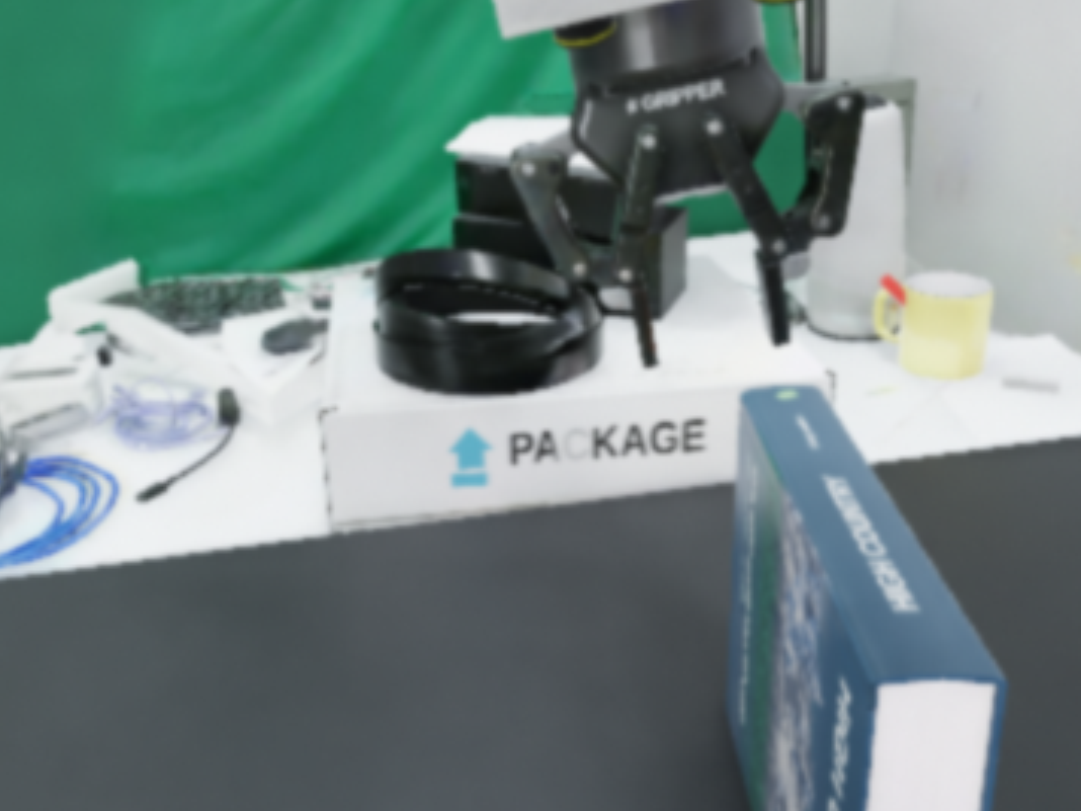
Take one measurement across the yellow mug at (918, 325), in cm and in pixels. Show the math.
Physical size ≈ 11.5 cm
Edges: (874, 325), (989, 325)
Size in pixels = 989 − 874 = 115 px
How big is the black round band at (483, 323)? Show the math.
Physical size ≈ 19.9 cm
Edges: (374, 323), (604, 323)
Size in pixels = 604 − 374 = 230 px
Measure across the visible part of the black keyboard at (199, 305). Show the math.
Physical size ≈ 16.7 cm
Edges: (149, 313), (282, 294)
Size in pixels = √((282 − 149)² + (313 − 294)²) = 134 px
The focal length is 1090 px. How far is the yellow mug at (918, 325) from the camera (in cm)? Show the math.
Distance = focal length × physical size / size in pixels = 1090 × 11.5 / 115 = 109.0 cm
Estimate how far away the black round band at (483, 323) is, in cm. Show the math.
Distance = focal length × physical size / size in pixels = 1090 × 19.9 / 230 = 94.3 cm
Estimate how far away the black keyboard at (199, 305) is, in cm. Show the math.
Distance = focal length × physical size / size in pixels = 1090 × 16.7 / 134 = 135.8 cm
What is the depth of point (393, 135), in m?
1.452
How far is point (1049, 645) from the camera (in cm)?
68.8
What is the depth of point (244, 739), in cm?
66.2
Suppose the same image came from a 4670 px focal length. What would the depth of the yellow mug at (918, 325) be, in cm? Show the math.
Distance = focal length × physical size / size in pixels = 4670 × 11.5 / 115 = 467.0 cm
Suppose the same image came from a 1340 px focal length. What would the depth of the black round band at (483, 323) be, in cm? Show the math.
Distance = focal length × physical size / size in pixels = 1340 × 19.9 / 230 = 115.9 cm
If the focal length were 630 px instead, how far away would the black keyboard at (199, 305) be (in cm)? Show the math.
Distance = focal length × physical size / size in pixels = 630 × 16.7 / 134 = 78.5 cm
